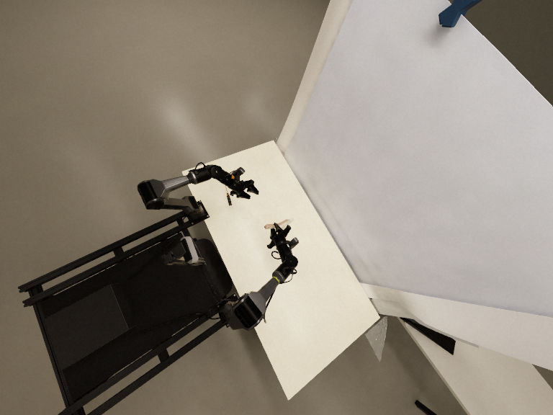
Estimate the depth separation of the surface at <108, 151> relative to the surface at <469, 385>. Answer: 2.4 ft
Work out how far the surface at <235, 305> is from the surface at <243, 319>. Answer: 0.2 ft
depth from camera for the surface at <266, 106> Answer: 8.0 ft
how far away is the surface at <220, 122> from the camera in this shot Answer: 7.2 ft
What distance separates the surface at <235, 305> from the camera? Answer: 1.9 ft
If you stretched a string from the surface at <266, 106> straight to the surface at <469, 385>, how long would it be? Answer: 10.2 ft
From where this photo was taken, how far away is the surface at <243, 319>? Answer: 1.9 ft
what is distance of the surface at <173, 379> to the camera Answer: 4.6 ft
